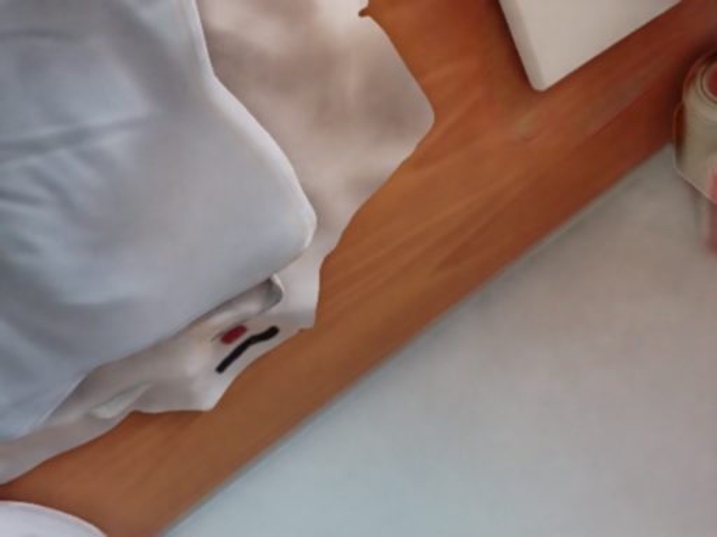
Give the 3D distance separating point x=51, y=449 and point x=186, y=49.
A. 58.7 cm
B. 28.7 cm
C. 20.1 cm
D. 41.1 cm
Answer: B.
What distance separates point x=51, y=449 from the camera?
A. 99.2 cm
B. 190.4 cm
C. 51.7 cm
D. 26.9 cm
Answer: C.
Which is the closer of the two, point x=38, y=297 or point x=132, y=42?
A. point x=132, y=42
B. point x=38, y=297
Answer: A.
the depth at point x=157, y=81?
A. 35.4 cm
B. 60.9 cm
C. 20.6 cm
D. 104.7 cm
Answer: A.
